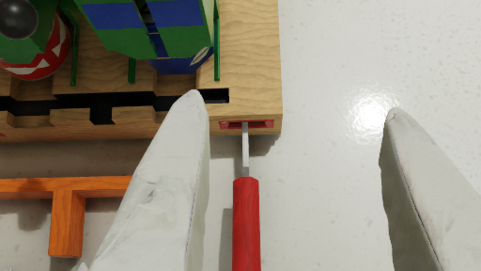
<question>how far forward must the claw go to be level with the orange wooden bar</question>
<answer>The forward offset of the orange wooden bar from the gripper's fingertips along the tool axis is 0.14 metres.</answer>
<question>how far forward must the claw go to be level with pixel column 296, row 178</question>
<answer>The forward offset of pixel column 296, row 178 from the gripper's fingertips along the tool axis is 0.18 metres.</answer>
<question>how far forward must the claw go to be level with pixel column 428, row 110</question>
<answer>The forward offset of pixel column 428, row 110 from the gripper's fingertips along the tool axis is 0.23 metres.</answer>
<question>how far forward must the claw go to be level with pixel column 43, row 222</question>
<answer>The forward offset of pixel column 43, row 222 from the gripper's fingertips along the tool axis is 0.15 metres.</answer>
